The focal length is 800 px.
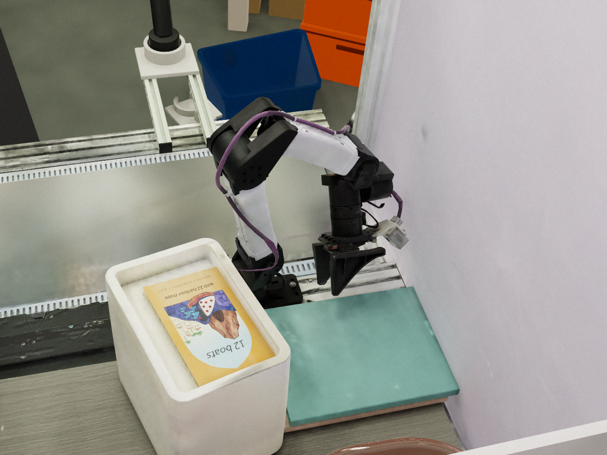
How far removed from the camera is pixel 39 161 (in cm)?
177.3

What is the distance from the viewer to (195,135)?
6.176ft

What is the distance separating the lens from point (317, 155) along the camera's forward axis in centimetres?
130.9

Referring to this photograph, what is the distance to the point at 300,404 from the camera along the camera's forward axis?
4.447 ft

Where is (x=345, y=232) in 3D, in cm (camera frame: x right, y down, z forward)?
(7.7, 1.0, 144.3)

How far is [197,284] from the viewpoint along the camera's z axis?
124.6 cm

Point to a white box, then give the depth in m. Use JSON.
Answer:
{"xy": [216, 427], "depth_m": 1.158}

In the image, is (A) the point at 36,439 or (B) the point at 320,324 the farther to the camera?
(B) the point at 320,324

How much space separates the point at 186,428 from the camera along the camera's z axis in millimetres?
1117

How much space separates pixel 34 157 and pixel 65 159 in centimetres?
6.7

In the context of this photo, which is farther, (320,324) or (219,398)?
(320,324)

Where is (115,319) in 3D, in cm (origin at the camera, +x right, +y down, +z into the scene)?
(-29.2, 14.3, 123.4)

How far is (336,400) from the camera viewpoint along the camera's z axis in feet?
4.48

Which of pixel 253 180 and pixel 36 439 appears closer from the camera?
pixel 253 180

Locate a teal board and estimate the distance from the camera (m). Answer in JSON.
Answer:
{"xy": [362, 368], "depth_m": 1.416}

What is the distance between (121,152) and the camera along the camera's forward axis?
1.82 m

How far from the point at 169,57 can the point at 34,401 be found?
0.95 metres

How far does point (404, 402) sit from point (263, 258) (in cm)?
35.2

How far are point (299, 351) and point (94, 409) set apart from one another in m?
0.37
